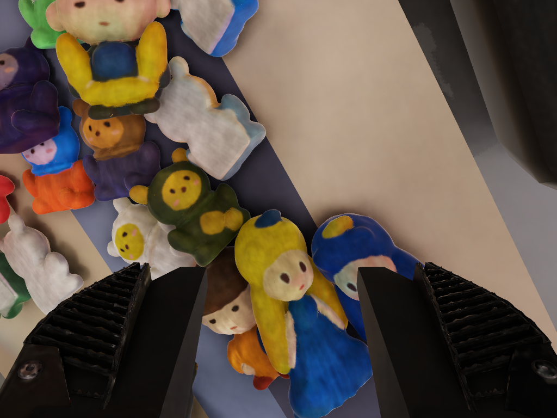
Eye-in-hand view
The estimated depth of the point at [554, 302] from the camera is 0.668 m.
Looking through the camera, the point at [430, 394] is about 0.104 m away.
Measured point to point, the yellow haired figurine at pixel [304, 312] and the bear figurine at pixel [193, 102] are 0.110 m apart.
